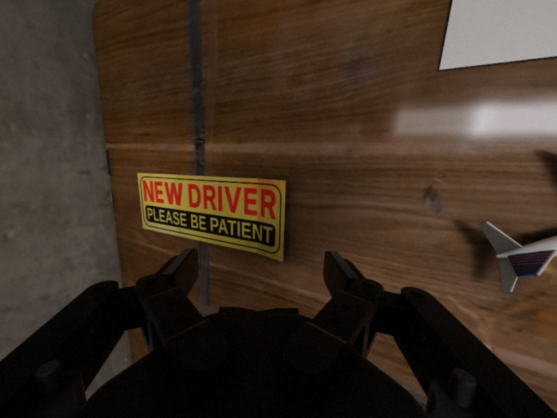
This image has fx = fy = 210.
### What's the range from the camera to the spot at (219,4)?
About 24.3 centimetres from the camera.

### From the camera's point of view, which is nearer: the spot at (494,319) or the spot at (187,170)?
The spot at (494,319), by the look of it.

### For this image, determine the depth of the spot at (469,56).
Depth: 17.6 centimetres.

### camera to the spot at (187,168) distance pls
That's 30.5 centimetres.

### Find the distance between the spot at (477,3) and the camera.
Its depth is about 16.9 centimetres.

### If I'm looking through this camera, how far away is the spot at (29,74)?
It's 27.2 centimetres away.

